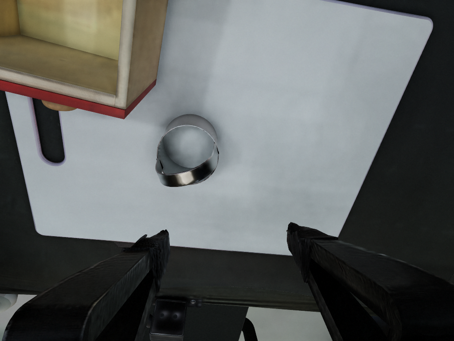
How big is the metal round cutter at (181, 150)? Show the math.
Actual span ≈ 5.6 cm
Edges: (156, 150), (218, 150)
Span in the image = 218 - 156 = 62 px
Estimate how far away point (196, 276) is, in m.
0.36
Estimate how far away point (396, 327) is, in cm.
6.7
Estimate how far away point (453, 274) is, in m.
0.38
